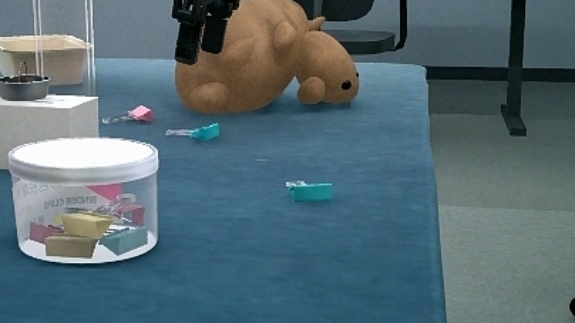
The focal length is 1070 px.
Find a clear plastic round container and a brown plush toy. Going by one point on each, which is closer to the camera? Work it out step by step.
Clear plastic round container: at (133, 211), depth ≈ 70.1 cm
Brown plush toy: at (273, 56), depth ≈ 122.0 cm
Compare the depths: 70.1 < 122.0
Closer to the camera: clear plastic round container
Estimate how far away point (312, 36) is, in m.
1.256
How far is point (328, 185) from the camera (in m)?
0.845
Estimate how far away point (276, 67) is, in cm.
122.3
